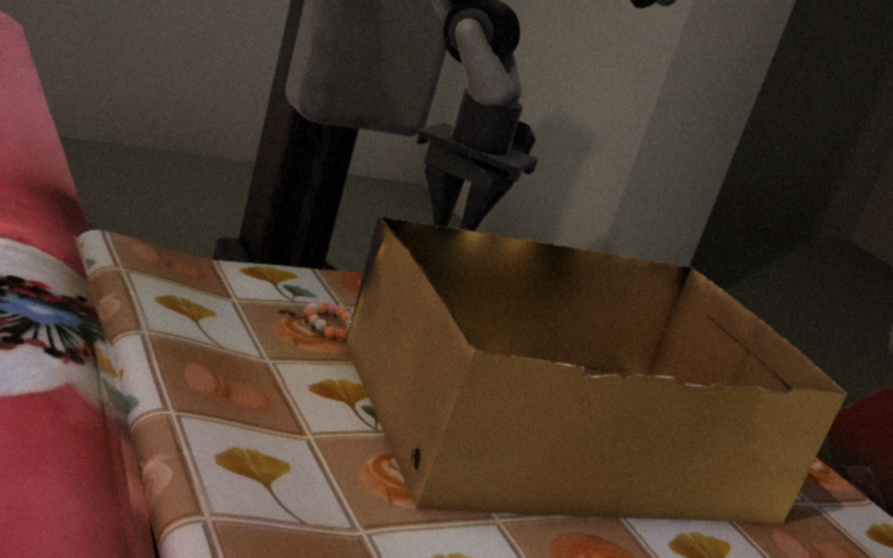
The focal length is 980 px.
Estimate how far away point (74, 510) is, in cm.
50.8
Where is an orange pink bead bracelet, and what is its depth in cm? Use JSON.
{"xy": [313, 310], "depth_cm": 84.3}
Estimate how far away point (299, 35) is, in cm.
116.7
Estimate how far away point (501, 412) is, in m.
0.623
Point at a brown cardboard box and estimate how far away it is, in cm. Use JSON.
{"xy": [609, 380], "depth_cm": 63.6}
